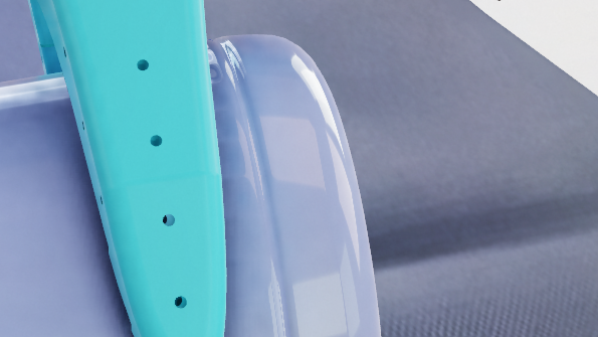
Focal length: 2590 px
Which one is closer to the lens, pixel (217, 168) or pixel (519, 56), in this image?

Pixel (217, 168).

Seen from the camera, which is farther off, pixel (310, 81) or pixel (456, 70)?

Pixel (456, 70).

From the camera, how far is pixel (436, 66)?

About 58.4 cm.

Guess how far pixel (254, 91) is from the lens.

About 33.6 cm.

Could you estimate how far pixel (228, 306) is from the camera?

About 32.4 cm.

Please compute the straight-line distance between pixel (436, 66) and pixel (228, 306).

About 26.7 cm.

